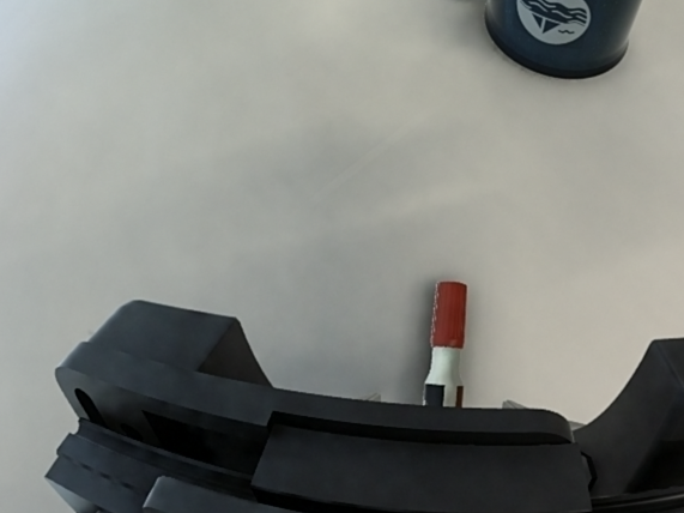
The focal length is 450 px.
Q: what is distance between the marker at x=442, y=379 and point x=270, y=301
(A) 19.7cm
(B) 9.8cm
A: B
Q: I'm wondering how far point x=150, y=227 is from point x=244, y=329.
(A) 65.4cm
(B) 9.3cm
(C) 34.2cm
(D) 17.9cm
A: B
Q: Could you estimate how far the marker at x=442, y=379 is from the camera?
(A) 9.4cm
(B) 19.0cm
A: B
